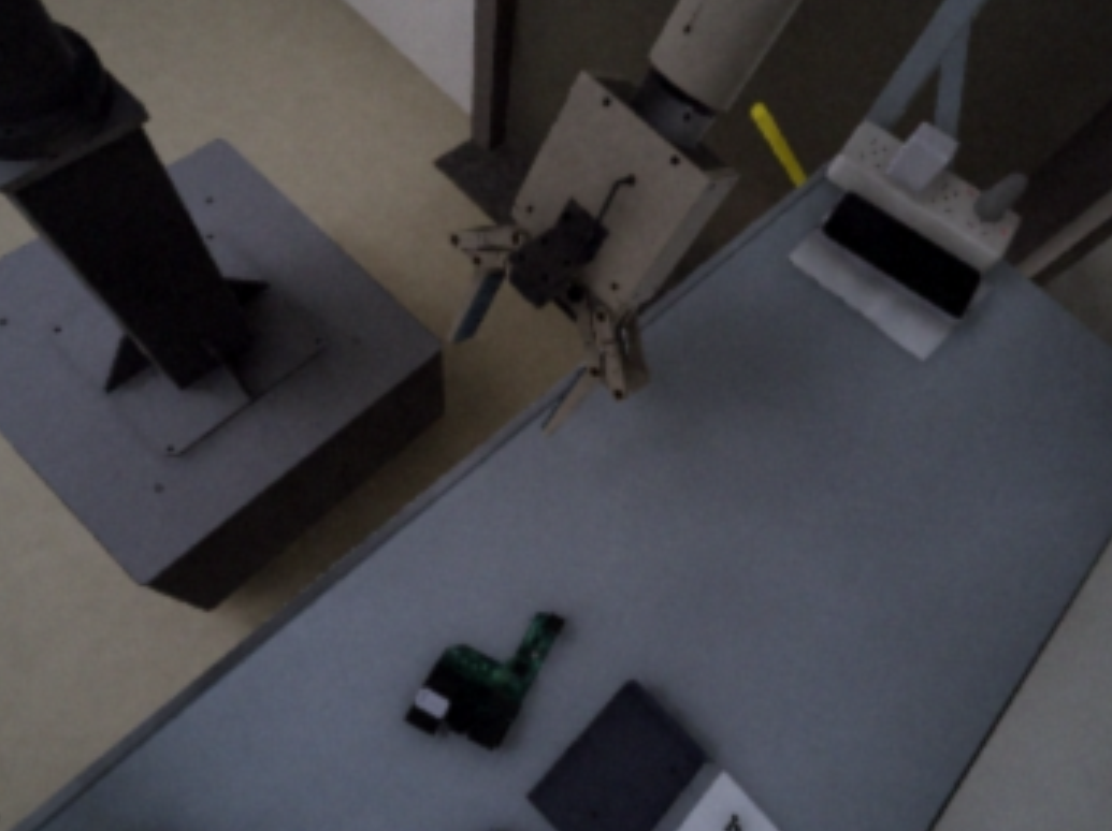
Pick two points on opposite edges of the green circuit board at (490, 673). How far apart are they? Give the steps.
Real size ≈ 5.9 cm
Edge pixels: (444, 649), (526, 692)
Size in the image = √((526 - 444)² + (692 - 649)²) = 93 px
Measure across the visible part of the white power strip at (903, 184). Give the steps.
Real size ≈ 17.4 cm
Edge pixels: (844, 148), (1008, 247)
Size in the image = √((1008 - 844)² + (247 - 148)²) = 192 px
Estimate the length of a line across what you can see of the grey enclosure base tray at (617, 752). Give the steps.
Real size ≈ 7.1 cm
Edge pixels: (574, 742), (660, 818)
Size in the image = √((660 - 574)² + (818 - 742)²) = 115 px
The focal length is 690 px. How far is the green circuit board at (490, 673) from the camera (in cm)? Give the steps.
Depth = focal length · real size / size in the image = 690 · 5.9 / 93 = 43.8 cm
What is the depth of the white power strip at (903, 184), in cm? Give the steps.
Depth = focal length · real size / size in the image = 690 · 17.4 / 192 = 62.5 cm
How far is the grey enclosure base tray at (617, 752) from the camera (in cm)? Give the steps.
Depth = focal length · real size / size in the image = 690 · 7.1 / 115 = 42.6 cm
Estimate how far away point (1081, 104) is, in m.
0.730
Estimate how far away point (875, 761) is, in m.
0.467
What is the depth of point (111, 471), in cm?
87.0
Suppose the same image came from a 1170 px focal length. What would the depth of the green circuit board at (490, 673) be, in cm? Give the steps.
Depth = focal length · real size / size in the image = 1170 · 5.9 / 93 = 74.2 cm
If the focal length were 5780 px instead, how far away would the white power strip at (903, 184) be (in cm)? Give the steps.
Depth = focal length · real size / size in the image = 5780 · 17.4 / 192 = 523.8 cm
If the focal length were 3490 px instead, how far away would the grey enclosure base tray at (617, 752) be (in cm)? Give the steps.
Depth = focal length · real size / size in the image = 3490 · 7.1 / 115 = 215.5 cm
